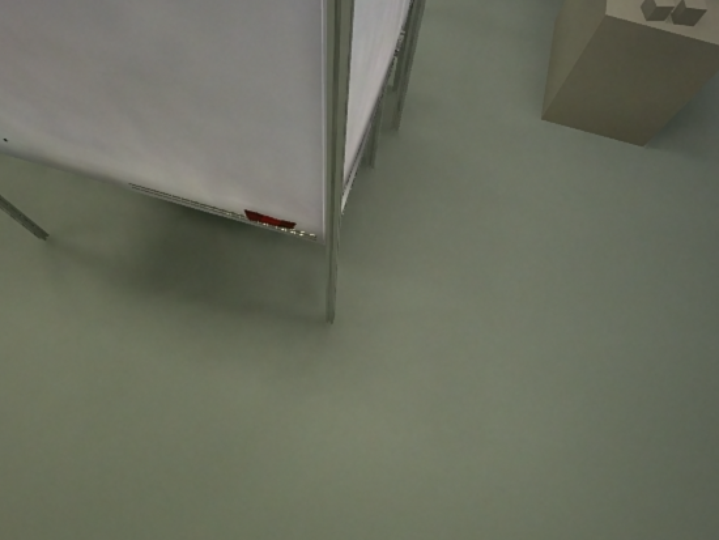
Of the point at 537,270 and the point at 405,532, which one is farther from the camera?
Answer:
point at 537,270
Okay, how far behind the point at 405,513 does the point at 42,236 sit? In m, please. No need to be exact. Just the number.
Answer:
0.3
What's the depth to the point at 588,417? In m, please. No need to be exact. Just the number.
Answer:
2.0
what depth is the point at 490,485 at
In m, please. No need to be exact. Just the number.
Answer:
1.9
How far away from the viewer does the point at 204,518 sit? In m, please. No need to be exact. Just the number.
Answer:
1.8
